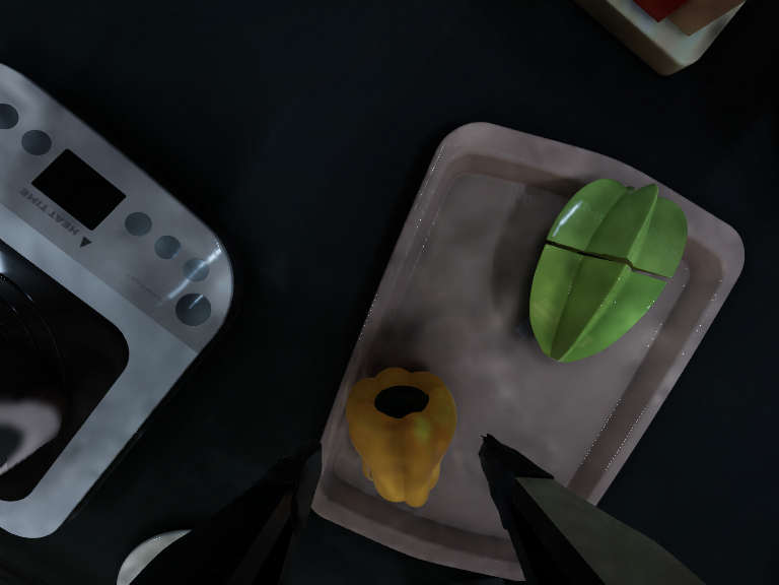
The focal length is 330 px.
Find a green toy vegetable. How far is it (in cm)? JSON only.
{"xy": [575, 279], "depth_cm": 13.4}
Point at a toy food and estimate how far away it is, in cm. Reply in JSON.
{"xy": [394, 412], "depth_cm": 14.3}
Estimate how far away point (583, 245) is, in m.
0.132
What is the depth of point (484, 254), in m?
0.160
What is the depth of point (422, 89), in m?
0.148
